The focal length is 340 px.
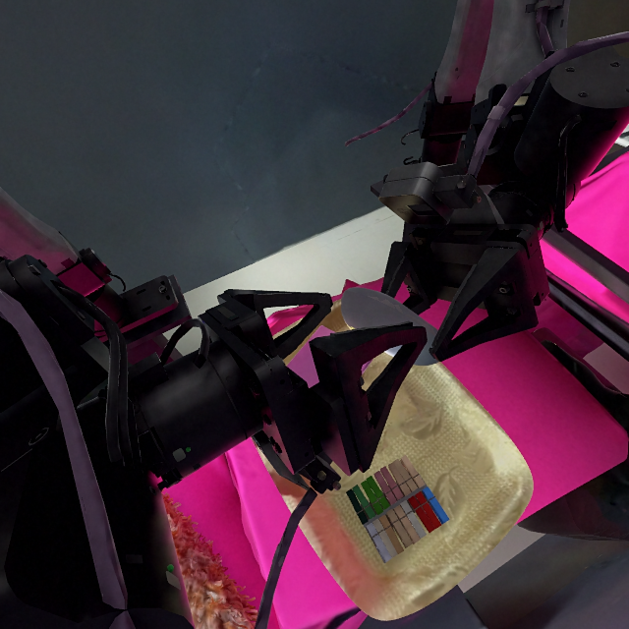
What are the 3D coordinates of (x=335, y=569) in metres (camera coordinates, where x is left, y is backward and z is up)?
(-0.018, -0.289, -0.219)

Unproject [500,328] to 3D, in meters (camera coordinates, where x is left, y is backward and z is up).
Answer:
(-0.130, -0.234, -0.010)

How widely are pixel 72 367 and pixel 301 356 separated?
0.943ft

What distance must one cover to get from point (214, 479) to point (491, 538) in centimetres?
35.4

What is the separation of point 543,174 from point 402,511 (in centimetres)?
31.3

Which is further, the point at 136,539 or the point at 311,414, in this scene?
the point at 311,414

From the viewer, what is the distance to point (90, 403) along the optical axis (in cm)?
15.7

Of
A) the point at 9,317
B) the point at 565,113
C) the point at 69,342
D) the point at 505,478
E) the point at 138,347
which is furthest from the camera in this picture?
the point at 138,347

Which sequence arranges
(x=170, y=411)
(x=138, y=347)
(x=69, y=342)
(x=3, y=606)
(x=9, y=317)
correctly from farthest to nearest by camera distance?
(x=138, y=347), (x=170, y=411), (x=69, y=342), (x=9, y=317), (x=3, y=606)

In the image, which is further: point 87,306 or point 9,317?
point 87,306

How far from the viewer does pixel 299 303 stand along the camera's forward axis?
0.838ft

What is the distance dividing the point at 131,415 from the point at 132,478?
2.9 cm

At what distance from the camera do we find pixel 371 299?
21.0 cm

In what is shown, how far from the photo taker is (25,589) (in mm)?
71

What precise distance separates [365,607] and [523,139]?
1.262 ft

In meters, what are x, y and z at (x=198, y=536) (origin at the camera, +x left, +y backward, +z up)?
(0.151, -0.435, -0.287)

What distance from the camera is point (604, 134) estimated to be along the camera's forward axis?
211mm

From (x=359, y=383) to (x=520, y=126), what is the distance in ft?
0.880

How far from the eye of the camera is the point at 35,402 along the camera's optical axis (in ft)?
0.439

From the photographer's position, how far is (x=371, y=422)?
170 mm

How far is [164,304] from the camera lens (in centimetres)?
51.0

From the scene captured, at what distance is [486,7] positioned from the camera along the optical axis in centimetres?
38.2
